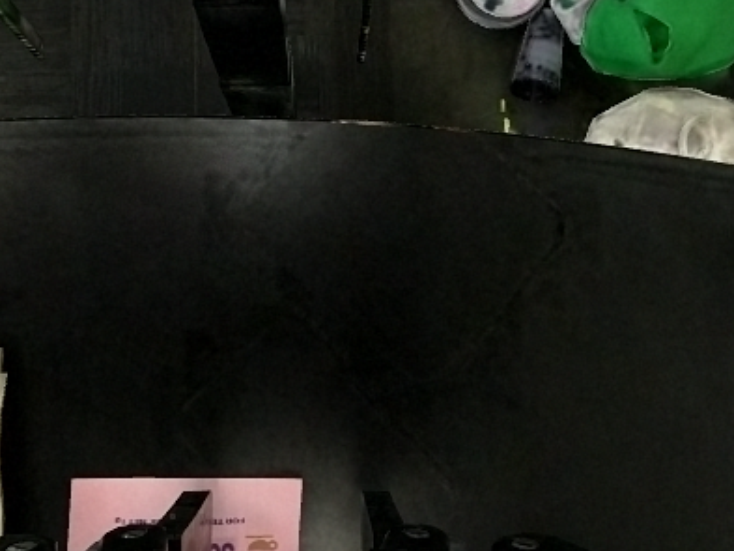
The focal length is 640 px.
Between the green bag @ <686, 19> and the grey round dish @ <497, 21>, the distance is 12 in.
The photo places the grey round dish @ <497, 21> at a depth of 48 in.
How much farther the green bag @ <686, 19> is than pixel <294, 391> from the camera: 35 in.
Between pixel <118, 98> and pixel <118, 200>, the one more in the foreground is pixel <118, 200>.
The black tumbler @ <538, 83> sits 48 in from the camera.
From where the picture was taken, pixel <309, 53> is about 47 in away.
